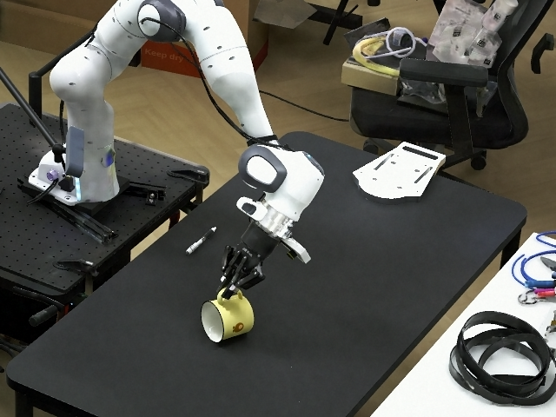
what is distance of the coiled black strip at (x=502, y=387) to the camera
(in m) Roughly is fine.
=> 4.0m.
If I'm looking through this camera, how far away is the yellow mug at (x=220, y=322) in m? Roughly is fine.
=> 4.2m.
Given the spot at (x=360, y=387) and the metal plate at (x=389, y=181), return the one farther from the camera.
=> The metal plate at (x=389, y=181).
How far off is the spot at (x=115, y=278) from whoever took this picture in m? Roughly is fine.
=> 4.3m.
